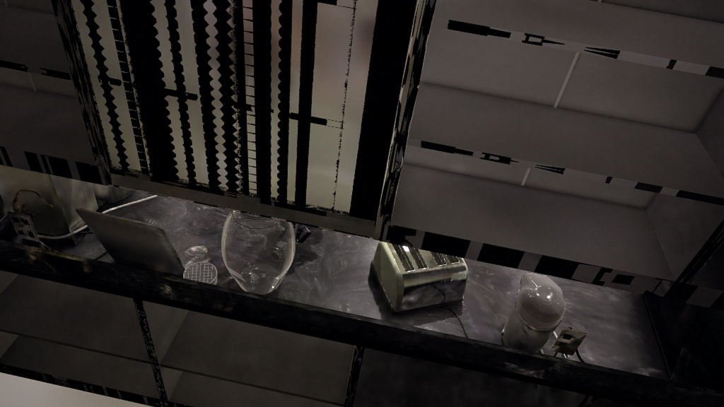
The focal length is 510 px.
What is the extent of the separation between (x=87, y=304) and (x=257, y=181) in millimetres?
1361

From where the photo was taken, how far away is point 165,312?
2011mm

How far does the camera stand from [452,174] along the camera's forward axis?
1572 millimetres

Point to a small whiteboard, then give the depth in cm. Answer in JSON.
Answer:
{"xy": [117, 233], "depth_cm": 162.8}

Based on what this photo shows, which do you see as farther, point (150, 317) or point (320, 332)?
point (150, 317)

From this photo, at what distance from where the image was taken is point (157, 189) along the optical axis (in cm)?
145.5

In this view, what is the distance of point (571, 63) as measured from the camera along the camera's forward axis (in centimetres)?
131.4

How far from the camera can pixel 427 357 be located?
1.707m

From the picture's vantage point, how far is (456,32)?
1.312m

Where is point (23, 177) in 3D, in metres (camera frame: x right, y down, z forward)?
(-1.103, -0.084, 1.673)

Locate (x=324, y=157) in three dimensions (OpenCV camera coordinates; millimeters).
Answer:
(-95, -116, 1285)

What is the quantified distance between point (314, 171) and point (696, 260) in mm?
979

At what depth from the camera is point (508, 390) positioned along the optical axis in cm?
215.0

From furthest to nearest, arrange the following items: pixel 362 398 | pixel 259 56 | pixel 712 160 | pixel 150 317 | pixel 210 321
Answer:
pixel 210 321 > pixel 362 398 > pixel 150 317 > pixel 712 160 > pixel 259 56

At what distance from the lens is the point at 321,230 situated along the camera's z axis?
2.081m

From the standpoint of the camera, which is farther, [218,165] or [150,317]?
[150,317]

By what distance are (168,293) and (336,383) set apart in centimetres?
77.1

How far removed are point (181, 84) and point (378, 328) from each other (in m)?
0.971
